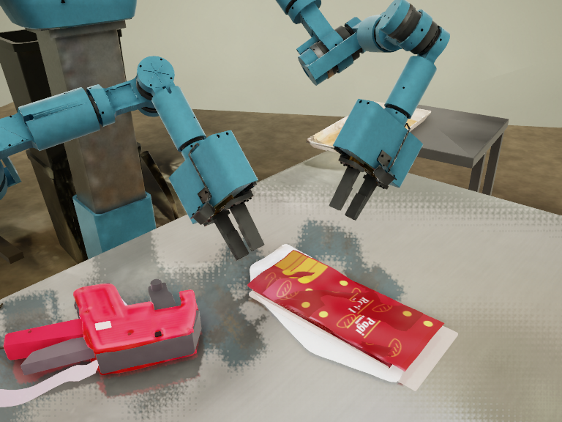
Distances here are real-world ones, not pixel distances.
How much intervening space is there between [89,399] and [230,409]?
16.6 centimetres

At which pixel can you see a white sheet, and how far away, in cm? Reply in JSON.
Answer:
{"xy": [325, 350], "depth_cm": 62.8}

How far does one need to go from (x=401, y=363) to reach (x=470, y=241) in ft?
1.103

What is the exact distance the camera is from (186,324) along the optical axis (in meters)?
0.620

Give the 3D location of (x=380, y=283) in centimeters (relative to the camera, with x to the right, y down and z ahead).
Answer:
(15.1, 11.0, 74.9)

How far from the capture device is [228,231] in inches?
29.59

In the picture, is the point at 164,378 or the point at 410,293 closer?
the point at 164,378

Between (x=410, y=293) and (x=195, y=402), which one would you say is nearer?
(x=195, y=402)

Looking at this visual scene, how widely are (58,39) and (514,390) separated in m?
0.932

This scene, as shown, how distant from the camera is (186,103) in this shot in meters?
0.746

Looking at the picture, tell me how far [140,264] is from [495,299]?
0.547 meters

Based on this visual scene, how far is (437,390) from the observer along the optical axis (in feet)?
1.878

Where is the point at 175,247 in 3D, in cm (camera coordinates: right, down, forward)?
(-18.1, 6.2, 85.1)

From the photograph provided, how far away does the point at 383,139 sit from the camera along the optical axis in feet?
2.519

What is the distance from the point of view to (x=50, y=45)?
0.954 m

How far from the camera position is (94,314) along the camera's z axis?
2.102 feet

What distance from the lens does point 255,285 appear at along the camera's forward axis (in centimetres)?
72.9

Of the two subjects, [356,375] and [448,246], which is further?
[448,246]
